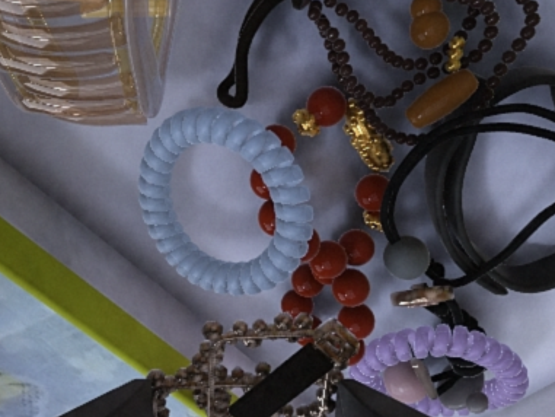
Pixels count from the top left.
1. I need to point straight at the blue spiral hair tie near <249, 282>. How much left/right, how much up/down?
2 mm to the right, 4 mm up
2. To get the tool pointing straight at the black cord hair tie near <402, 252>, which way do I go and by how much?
43 mm to the right, 11 mm up
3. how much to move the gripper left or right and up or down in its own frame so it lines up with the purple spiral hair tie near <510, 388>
83 mm to the right, 37 mm down
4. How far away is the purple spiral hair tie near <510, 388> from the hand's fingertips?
approx. 111 mm
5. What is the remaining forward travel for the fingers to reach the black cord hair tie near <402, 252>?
approx. 55 mm
